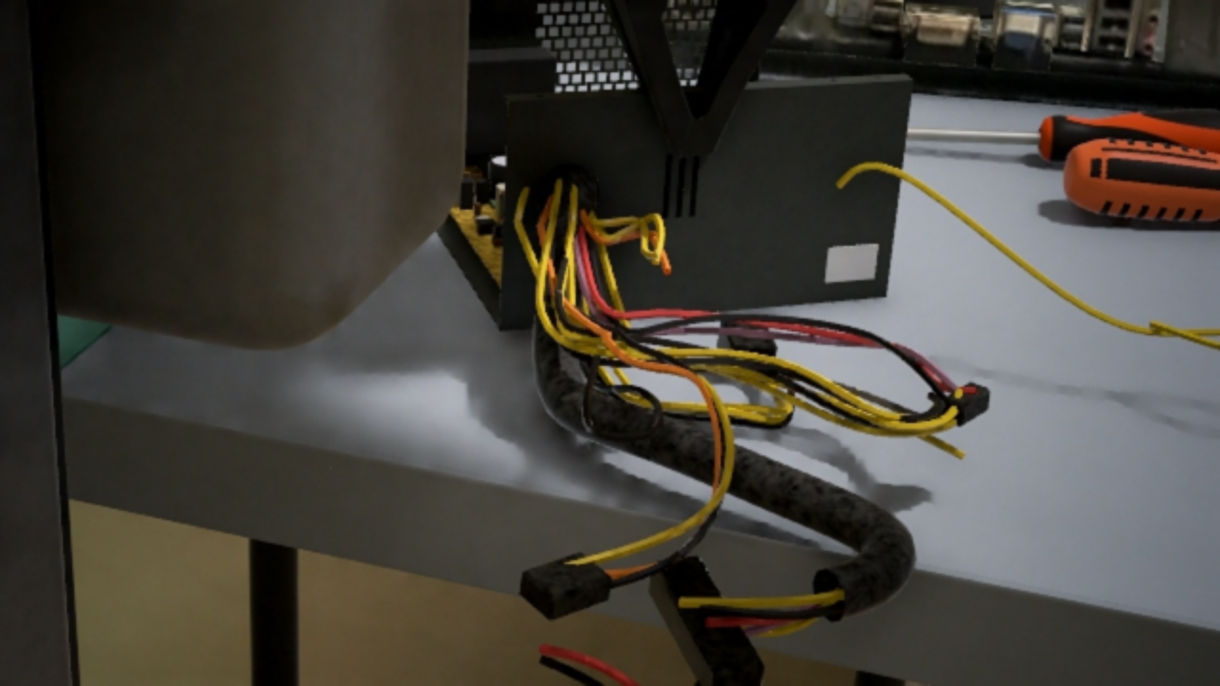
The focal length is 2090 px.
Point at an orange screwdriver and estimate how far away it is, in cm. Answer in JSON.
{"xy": [1144, 195], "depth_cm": 84.0}
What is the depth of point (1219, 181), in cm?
84.1
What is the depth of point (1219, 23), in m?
0.964
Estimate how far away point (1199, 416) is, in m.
0.697
